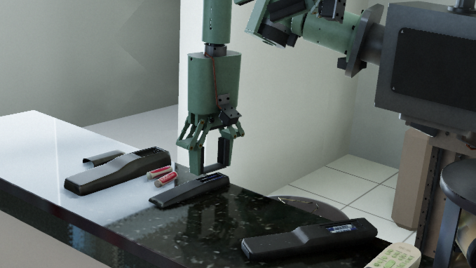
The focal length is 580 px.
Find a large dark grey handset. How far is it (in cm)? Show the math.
Position in the image: (161, 158)
Opposite edges: (66, 189), (169, 152)
Apparent size = sqrt((169 - 66)^2 + (189 - 152)^2) = 109 px
Real size ≈ 19.8 cm
Distance from the camera = focal length * real size / apparent size = 580 * 19.8 / 109 = 105.4 cm
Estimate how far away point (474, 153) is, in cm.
142.3
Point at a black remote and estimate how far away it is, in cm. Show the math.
Position in the image: (364, 233)
Opposite edges: (242, 249), (375, 227)
Apparent size = sqrt((375 - 242)^2 + (249 - 227)^2) = 135 px
Real size ≈ 21.1 cm
Distance from the camera = focal length * real size / apparent size = 580 * 21.1 / 135 = 90.7 cm
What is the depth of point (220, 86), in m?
0.96
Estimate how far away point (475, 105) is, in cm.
116.6
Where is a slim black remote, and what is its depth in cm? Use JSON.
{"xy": [200, 188], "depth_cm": 99.5}
